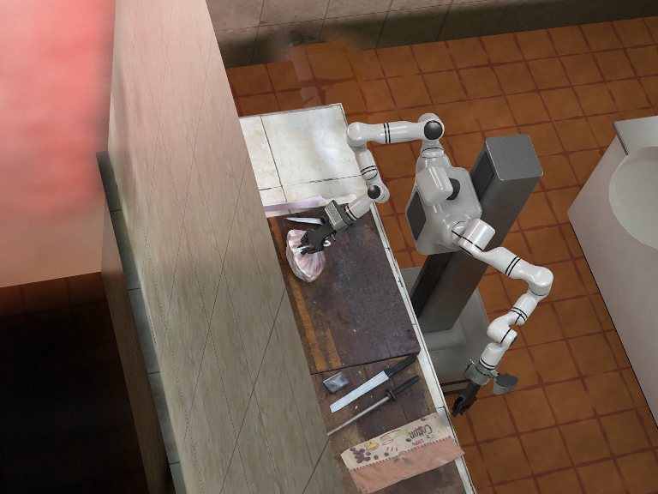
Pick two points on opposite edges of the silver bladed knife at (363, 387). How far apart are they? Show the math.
True size ≈ 35.6 cm
Opposite edges: (330, 408), (416, 355)
Apparent size = √((416 − 330)² + (408 − 355)²) = 101 px
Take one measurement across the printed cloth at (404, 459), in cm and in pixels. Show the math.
True size ≈ 16.8 cm
Opposite edges: (392, 429), (412, 476)
Apparent size = √((412 − 392)² + (476 − 429)²) = 51 px
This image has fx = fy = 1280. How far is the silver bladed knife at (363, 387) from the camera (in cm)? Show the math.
Depth = focal length × true size ÷ apparent size = 1280 × 35.6 ÷ 101 = 451.2 cm
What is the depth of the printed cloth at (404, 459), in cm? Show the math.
Depth = focal length × true size ÷ apparent size = 1280 × 16.8 ÷ 51 = 421.6 cm
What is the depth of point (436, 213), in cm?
423.2
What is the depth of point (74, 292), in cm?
529.6
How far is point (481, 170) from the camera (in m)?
4.236
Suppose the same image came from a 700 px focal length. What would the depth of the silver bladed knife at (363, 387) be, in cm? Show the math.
Depth = focal length × true size ÷ apparent size = 700 × 35.6 ÷ 101 = 246.7 cm
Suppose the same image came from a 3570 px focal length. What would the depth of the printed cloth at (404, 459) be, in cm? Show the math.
Depth = focal length × true size ÷ apparent size = 3570 × 16.8 ÷ 51 = 1176.0 cm
